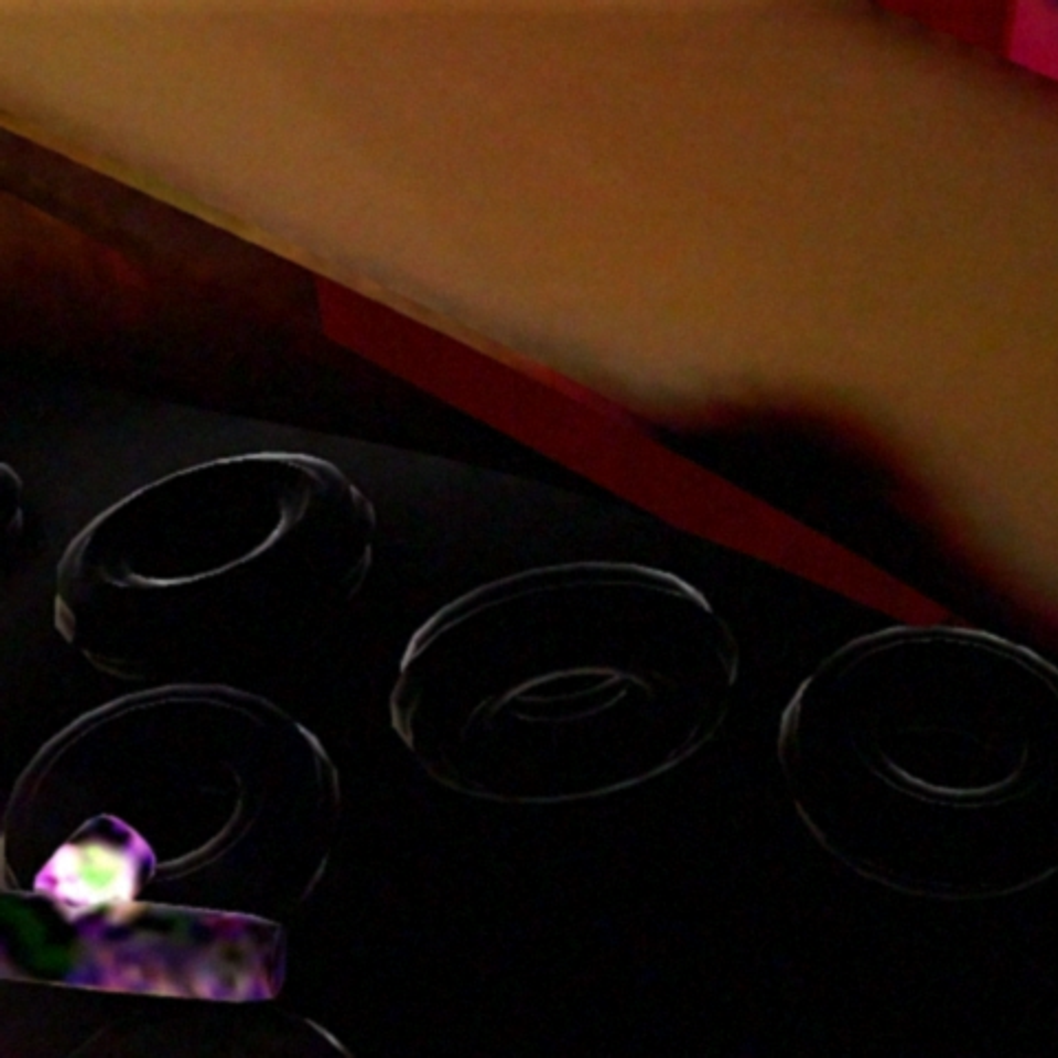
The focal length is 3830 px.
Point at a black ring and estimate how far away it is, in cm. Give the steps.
Position in the image: (488, 721)
Opposite edges: (392, 707), (738, 657)
Size in pixels = √((738 − 392)² + (707 − 657)²) = 350 px
Actual size ≈ 5.1 cm
Depth = focal length × actual size / size in pixels = 3830 × 5.1 / 350 = 55.8 cm
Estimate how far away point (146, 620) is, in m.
0.60
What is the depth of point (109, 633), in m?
0.60
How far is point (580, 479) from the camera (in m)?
0.68
